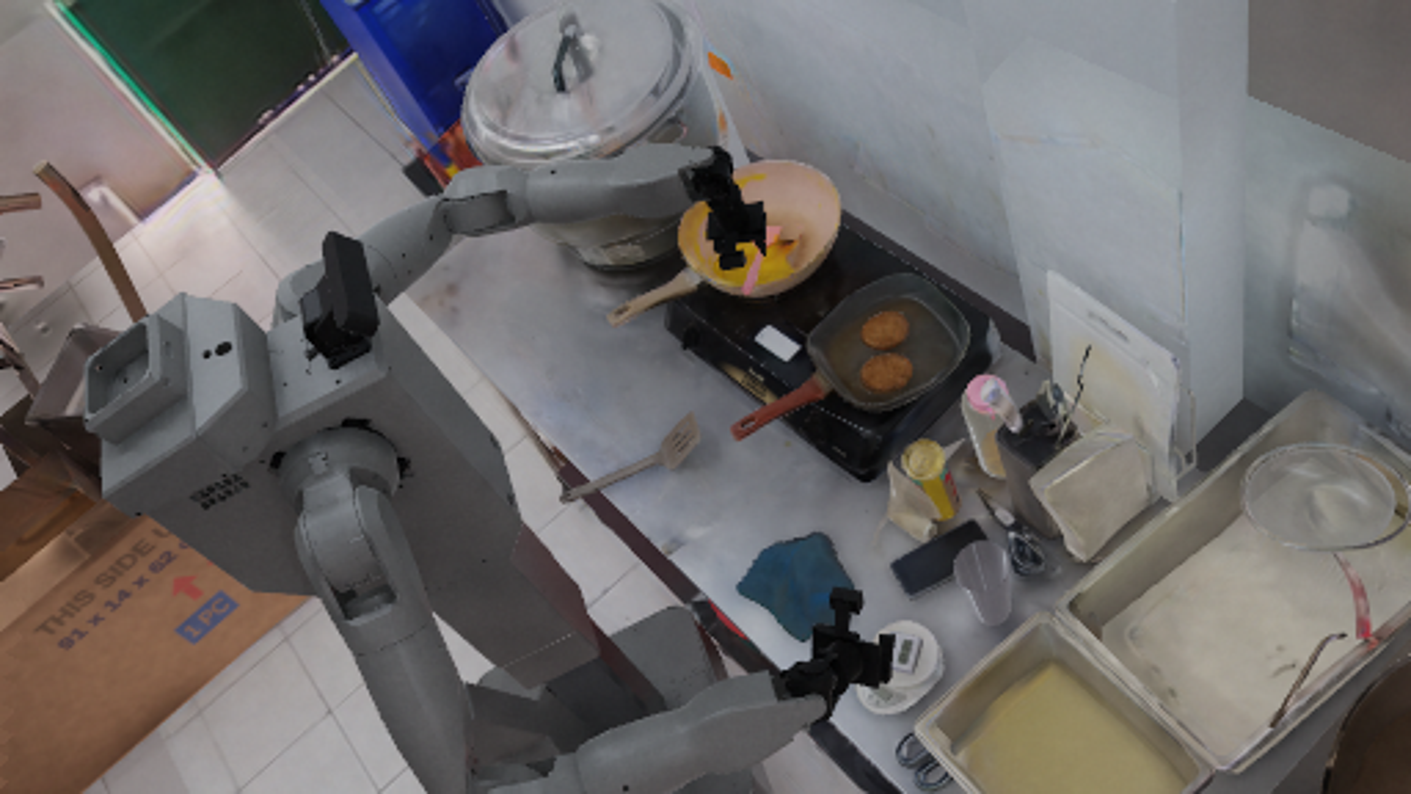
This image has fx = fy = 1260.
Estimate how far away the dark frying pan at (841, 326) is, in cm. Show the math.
Physical size ≈ 43.8 cm
Edges: (733, 436), (952, 304)
Size in the image = sqrt((952 - 733)^2 + (436 - 304)^2) = 256 px
Distance = focal length * physical size / size in the image = 1260 * 43.8 / 256 = 215.6 cm
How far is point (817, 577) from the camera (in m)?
2.085
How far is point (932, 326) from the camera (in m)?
2.175
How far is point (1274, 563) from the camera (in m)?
1.860
